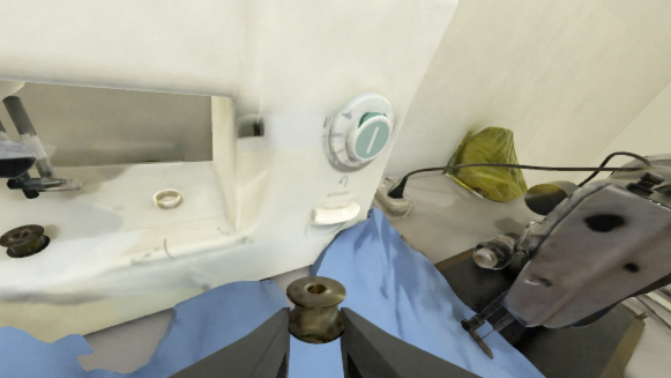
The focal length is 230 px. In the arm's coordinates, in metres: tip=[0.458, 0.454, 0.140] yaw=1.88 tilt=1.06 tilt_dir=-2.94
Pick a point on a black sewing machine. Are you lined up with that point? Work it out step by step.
Black sewing machine: at (551, 315)
Where the gripper would land if lowered straight down: below the image
Error right in the image ≈ 0.220 m
Error up in the image ≈ 0.059 m
Image right, in the arm's axes = (cos(yaw), sin(yaw)) = (cos(1.88), sin(1.88)) = (-0.304, 0.953)
Image up, in the arm's axes = (-sin(yaw), cos(yaw)) = (-0.953, -0.304)
Move = error right × image right + error up × image up = 0.220 × (-0.304, 0.953) + 0.059 × (-0.953, -0.304) = (-0.123, 0.192) m
Target = tip + move = (0.458, 0.454) + (-0.123, 0.192) = (0.335, 0.646) m
Distance to move = √((-0.123)² + 0.192²) = 0.228 m
Lined up (within 0.02 m)? 0.228 ≥ 0.02, so no
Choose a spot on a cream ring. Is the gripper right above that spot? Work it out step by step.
Cream ring: at (159, 194)
Where the gripper would land if lowered straight down: below the image
Error right in the image ≈ -0.139 m
Error up in the image ≈ 0.140 m
Image right, in the arm's axes = (cos(yaw), sin(yaw)) = (cos(1.88), sin(1.88)) = (-0.304, 0.953)
Image up, in the arm's axes = (-sin(yaw), cos(yaw)) = (-0.953, -0.304)
Move = error right × image right + error up × image up = -0.139 × (-0.304, 0.953) + 0.140 × (-0.953, -0.304) = (-0.091, -0.175) m
Target = tip + move = (0.458, 0.454) + (-0.091, -0.175) = (0.367, 0.279) m
Distance to move = √((-0.091)² + (-0.175)²) = 0.197 m
Lined up (within 0.02 m)? 0.197 ≥ 0.02, so no
